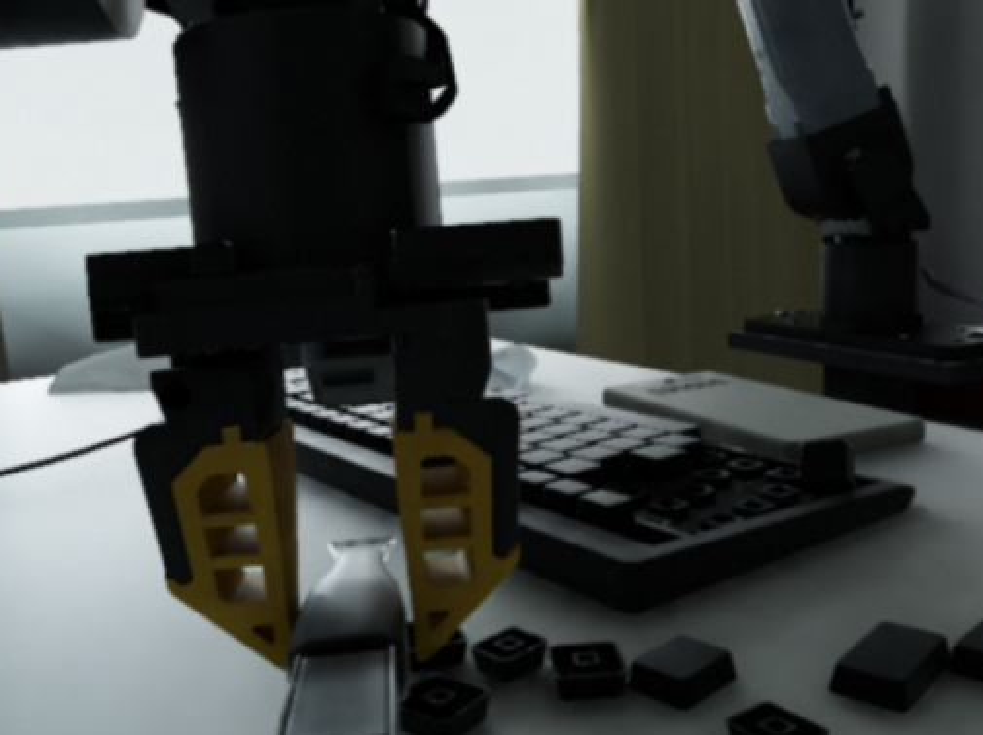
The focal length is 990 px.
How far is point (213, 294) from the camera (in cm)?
19.7
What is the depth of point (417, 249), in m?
0.20
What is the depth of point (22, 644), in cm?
29.5
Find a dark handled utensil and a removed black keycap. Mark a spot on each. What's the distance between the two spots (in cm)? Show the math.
Dark handled utensil: at (355, 617), depth ~ 21.2 cm
Removed black keycap: at (880, 671), depth ~ 22.7 cm
Difference in the image plane ~ 12.0 cm
Depth difference = 22.7 - 21.2 = 1.5 cm
Total distance = sqrt(difference in the image plane**2 + depth difference**2) = sqrt(12.0**2 + 1.5**2) = 12.1 cm
